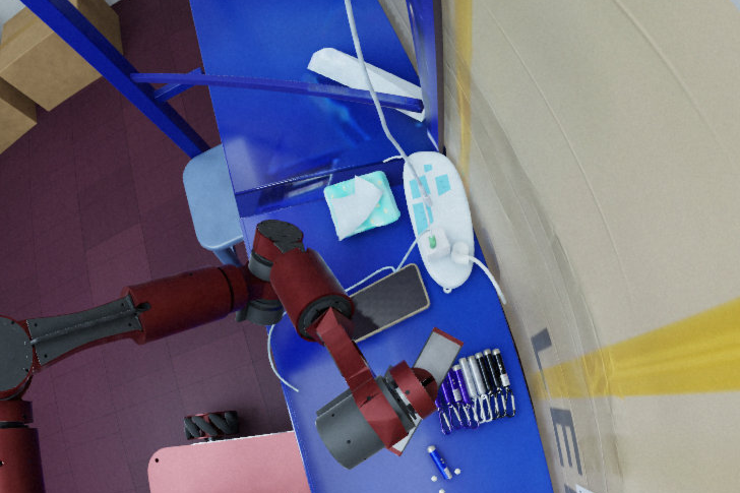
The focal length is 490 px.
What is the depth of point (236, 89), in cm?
97.8
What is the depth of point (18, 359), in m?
0.449
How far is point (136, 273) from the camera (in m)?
1.812
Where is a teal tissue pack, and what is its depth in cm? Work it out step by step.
Position in the image: (375, 196)
Edge pixels: (331, 213), (392, 192)
Apparent span = sqrt((392 - 331)^2 + (213 - 192)^2) = 65 px
Physical span ≈ 11.1 cm
Depth = focal length * physical span / apparent span = 490 * 11.1 / 65 = 83.7 cm
